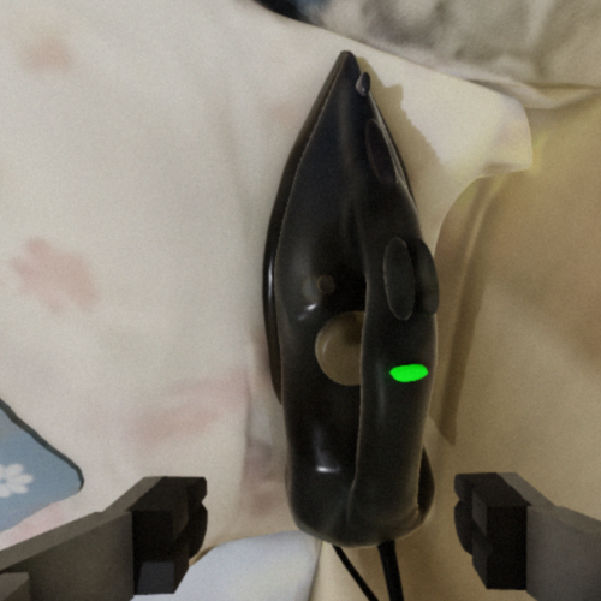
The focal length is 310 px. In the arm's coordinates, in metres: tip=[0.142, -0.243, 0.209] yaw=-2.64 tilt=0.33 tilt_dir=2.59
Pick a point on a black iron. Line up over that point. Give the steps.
Black iron: at (323, 232)
Where the gripper would land: (301, 347)
Error right in the picture ≈ 0.014 m
Error up in the picture ≈ 0.067 m
Picture right, in the arm's axes = (cos(yaw), sin(yaw)) = (cos(-2.64), sin(-2.64)) = (-0.877, -0.481)
Picture up, in the arm's axes = (-sin(yaw), cos(yaw)) = (0.481, -0.877)
Move = error right × picture right + error up × picture up = 0.014 × (-0.877, -0.481) + 0.067 × (0.481, -0.877) = (0.020, -0.065) m
Goal = tip + move = (0.142, -0.243) + (0.020, -0.065) = (0.162, -0.308) m
Distance to move = √(0.020² + (-0.065)²) = 0.068 m
Already lined up (within 0.02 m)? 0.068 ≥ 0.02, so no
